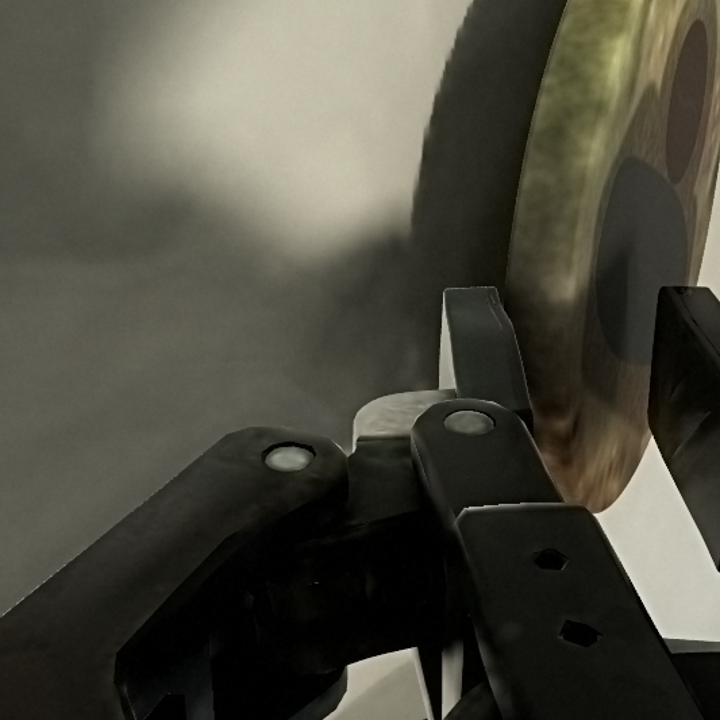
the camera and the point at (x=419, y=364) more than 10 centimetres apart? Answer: yes
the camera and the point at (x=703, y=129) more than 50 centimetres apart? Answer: no
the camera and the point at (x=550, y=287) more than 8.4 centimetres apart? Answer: yes
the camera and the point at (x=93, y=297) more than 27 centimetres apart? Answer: no
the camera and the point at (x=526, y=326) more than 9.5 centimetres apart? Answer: yes
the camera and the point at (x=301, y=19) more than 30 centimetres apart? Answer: no
